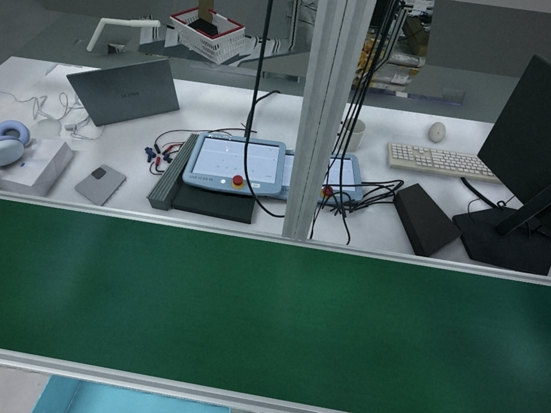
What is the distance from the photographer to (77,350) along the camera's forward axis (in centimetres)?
48.5

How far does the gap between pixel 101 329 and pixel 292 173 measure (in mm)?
394

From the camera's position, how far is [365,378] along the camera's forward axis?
482 millimetres

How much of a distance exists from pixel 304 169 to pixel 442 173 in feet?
2.740

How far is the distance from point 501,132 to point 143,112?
117.6 cm

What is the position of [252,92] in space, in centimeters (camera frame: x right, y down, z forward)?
(-9.7, -48.3, 132.6)

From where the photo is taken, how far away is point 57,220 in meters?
0.616

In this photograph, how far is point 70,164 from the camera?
1052mm

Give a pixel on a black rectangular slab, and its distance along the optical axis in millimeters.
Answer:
[232,209], 943 millimeters

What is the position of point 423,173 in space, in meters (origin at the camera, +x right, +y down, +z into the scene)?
(0.518, -0.114, 1.103)

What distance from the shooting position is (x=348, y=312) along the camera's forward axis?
0.539m

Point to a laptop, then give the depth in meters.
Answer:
[103, 97], 1.062 meters

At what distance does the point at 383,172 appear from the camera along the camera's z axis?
109.8cm

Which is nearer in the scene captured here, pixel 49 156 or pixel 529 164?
pixel 529 164

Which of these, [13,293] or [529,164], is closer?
[13,293]

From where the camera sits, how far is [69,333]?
49.9cm

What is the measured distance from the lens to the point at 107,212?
2.085ft

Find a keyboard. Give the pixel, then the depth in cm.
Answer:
(428, 156), 112.6 cm

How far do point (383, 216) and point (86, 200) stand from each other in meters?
0.925
